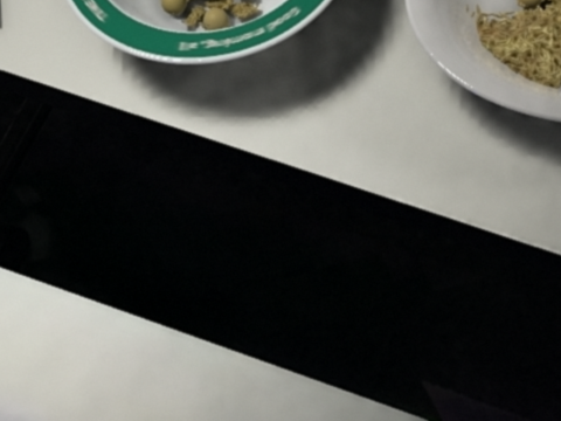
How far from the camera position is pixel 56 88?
63.4cm

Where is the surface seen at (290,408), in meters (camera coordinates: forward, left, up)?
(0.505, -0.005, -0.091)

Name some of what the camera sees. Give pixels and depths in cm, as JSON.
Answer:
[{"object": "rice", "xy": [494, 34], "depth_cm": 59.4}]

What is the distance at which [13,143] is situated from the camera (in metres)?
1.352

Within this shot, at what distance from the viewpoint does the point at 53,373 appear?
53.0 cm

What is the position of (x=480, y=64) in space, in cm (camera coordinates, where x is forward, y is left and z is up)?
(56.2, -10.5, 7.6)

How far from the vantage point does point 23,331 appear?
0.543m

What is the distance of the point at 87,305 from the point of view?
54.4cm

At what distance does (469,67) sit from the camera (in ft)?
1.827

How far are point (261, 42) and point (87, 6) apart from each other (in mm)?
98

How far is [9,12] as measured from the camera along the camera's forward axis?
2.177 ft

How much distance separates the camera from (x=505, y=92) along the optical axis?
546 mm
